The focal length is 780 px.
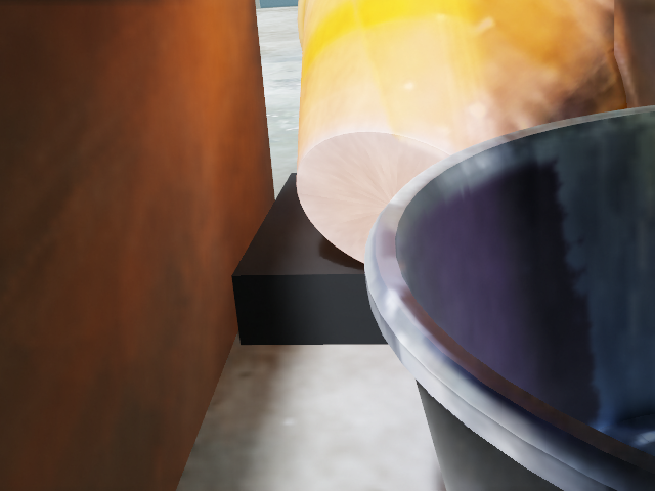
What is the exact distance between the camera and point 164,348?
330mm

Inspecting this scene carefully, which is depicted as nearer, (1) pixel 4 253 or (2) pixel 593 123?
(1) pixel 4 253

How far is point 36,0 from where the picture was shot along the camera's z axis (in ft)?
0.738

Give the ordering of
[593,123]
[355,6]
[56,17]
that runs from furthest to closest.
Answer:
[355,6]
[593,123]
[56,17]

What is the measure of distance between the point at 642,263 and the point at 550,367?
0.060 m

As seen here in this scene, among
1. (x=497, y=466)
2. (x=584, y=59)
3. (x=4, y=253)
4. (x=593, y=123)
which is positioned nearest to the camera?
(x=497, y=466)

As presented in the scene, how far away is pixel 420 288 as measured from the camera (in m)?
0.230

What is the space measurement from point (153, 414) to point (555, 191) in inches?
7.14

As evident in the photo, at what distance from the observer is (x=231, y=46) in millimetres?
485

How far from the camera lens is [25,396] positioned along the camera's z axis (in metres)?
0.210

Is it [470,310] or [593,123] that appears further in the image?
[593,123]

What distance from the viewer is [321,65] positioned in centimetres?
43.1

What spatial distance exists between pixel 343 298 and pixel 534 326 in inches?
5.81

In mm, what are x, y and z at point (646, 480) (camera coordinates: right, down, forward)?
(47, 35, 116)

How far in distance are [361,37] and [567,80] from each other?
0.109m

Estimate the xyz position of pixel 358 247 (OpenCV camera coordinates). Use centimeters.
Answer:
(1.7, 0.1, 42.0)

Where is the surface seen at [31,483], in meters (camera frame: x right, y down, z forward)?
(-0.080, 0.064, 0.211)

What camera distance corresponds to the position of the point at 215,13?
0.444 metres

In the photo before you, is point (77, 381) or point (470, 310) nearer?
point (77, 381)

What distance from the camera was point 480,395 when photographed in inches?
5.55

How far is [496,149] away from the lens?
286 mm

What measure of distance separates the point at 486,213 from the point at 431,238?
43 millimetres

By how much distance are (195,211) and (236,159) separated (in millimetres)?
107
